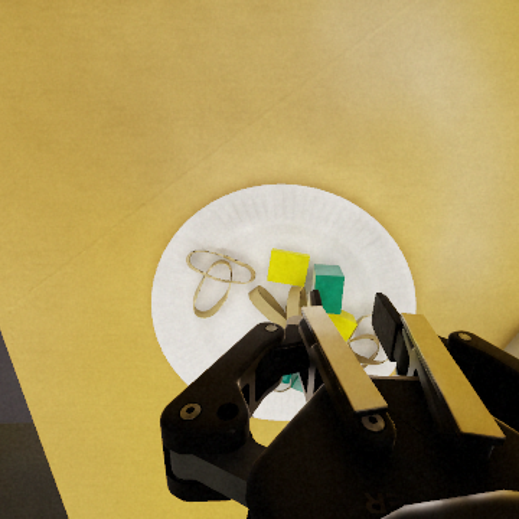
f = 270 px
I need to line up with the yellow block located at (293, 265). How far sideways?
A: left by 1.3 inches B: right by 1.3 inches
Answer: A
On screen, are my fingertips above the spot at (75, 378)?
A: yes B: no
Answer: A
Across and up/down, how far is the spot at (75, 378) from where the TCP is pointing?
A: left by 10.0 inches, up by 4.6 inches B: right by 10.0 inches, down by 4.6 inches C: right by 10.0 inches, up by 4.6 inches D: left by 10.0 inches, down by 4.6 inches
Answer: D
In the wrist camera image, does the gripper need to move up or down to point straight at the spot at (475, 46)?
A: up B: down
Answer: A
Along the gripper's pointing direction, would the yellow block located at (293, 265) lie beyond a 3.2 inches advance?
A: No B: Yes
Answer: A
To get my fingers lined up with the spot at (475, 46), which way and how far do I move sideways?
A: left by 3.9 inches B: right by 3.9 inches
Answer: B
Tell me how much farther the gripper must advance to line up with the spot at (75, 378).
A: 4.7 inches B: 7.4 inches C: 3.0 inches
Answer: C
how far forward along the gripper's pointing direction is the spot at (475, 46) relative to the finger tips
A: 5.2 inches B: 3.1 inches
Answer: B
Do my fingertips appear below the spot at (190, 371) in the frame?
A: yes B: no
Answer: B
